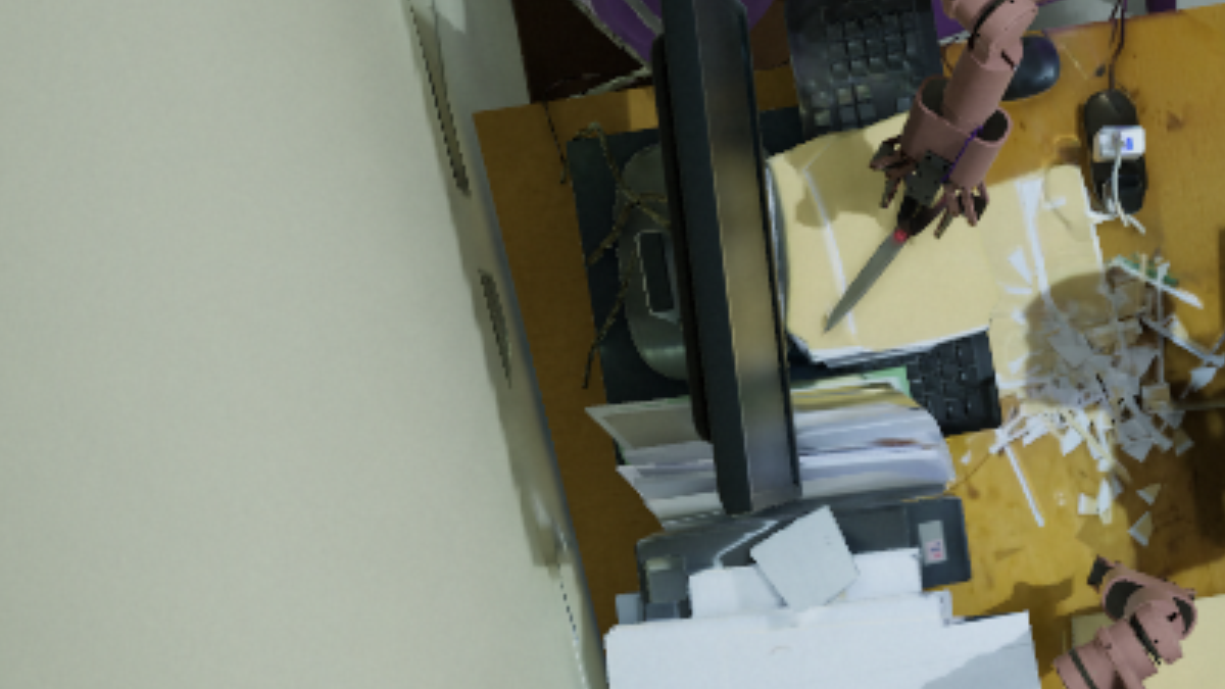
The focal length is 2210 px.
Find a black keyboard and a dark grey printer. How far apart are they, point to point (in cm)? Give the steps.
Black keyboard: pixel (871, 56), depth ≈ 220.6 cm
Dark grey printer: pixel (656, 568), depth ≈ 216.0 cm
Offset in the image plane ≈ 54.9 cm
Depth offset = 220.6 - 216.0 = 4.6 cm
Distance = sqrt(offset in the image plane^2 + depth offset^2) = sqrt(54.9^2 + 4.6^2) = 55.1 cm
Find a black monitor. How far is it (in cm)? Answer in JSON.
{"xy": [718, 114], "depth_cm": 189.8}
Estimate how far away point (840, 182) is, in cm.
218.4
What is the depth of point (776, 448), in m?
2.008
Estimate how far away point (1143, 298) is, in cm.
232.3
